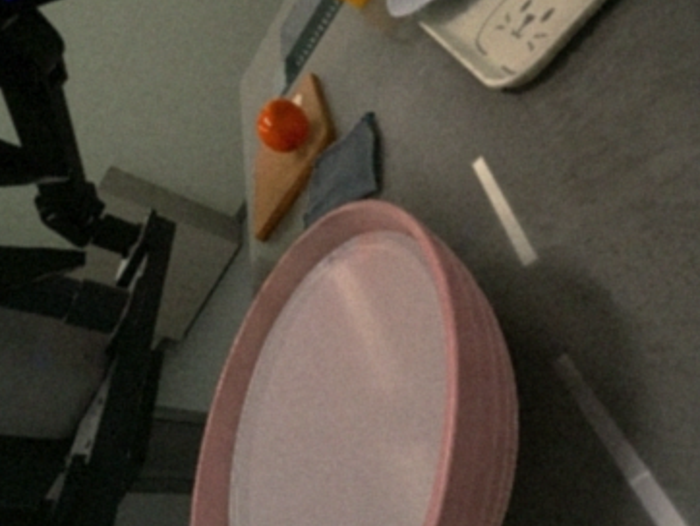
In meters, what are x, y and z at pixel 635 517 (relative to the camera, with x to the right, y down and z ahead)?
(0.112, 0.100, 0.142)

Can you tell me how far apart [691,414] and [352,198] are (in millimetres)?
346

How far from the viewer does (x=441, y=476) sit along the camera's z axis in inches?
4.65

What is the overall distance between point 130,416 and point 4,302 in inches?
7.60

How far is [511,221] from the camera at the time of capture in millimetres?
249

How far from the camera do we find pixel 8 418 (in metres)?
0.536

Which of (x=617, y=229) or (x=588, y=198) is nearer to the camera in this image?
(x=617, y=229)

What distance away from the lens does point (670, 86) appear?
0.190 meters

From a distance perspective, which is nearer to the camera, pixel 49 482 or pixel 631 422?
pixel 631 422

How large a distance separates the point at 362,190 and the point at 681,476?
1.127 ft

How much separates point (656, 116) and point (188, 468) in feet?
2.681

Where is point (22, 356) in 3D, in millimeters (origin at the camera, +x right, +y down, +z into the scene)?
(-357, 105, 508)

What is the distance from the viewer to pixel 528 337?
0.686 feet

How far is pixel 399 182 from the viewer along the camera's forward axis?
0.385 m

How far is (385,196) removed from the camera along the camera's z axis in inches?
15.63

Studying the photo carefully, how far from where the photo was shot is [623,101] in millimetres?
210

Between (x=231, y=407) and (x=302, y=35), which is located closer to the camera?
(x=231, y=407)
